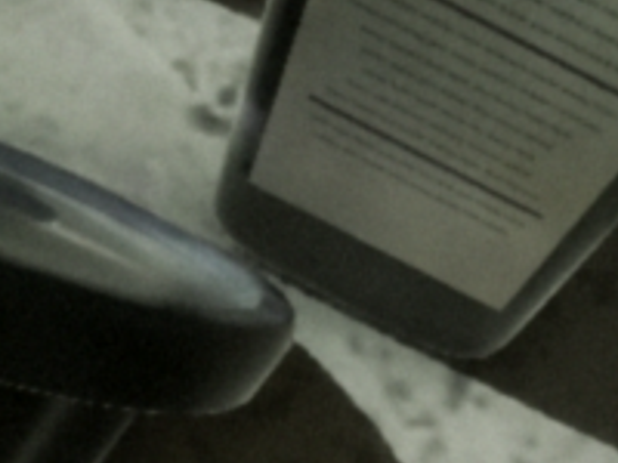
<question>Check which of the spot at pixel (304, 16) and the spot at pixel (295, 390) is farther from the camera.
(A) the spot at pixel (295, 390)
(B) the spot at pixel (304, 16)</question>
<answer>A</answer>
<question>The spot at pixel (273, 146) is less than 8 centimetres from camera, true?
(A) Yes
(B) No</question>
<answer>B</answer>
<question>Depth of the spot at pixel (424, 300) from the viewer?
(A) 9.9 centimetres
(B) 14.9 centimetres
(C) 22.6 centimetres
(D) 34.3 centimetres</question>
<answer>C</answer>
<question>distance from camera to the spot at pixel (607, 325)?
(A) 25.1 centimetres
(B) 16.9 centimetres
(C) 37.2 centimetres
(D) 55.1 centimetres</question>
<answer>A</answer>
<question>Looking at this photo, what's the depth of the spot at pixel (149, 177)?
(A) 116.9 centimetres
(B) 11.4 centimetres
(C) 24.7 centimetres
(D) 53.8 centimetres</question>
<answer>C</answer>
<question>Give me the range from the camera to the spot at pixel (72, 449).
(A) 9.9 centimetres
(B) 18.5 centimetres</question>
<answer>B</answer>
<question>how far the spot at pixel (304, 16) from the spot at pixel (72, 449)
(A) 5.9 centimetres
(B) 11.9 centimetres</question>
<answer>A</answer>
